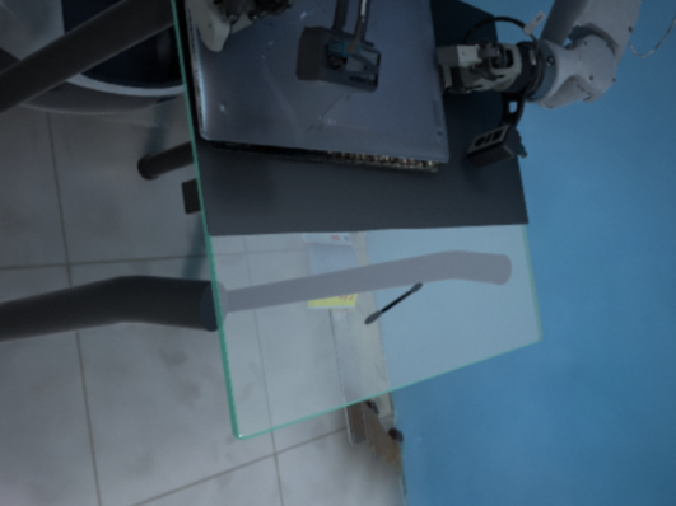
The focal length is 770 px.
What distance separates pixel [75, 300] from the camera in metres? Answer: 0.71
Say which is nearer to the lens: pixel [371, 496] or pixel [57, 158]. Answer: pixel [57, 158]
How far is pixel [75, 376] to pixel [57, 158] in metres? Answer: 0.40
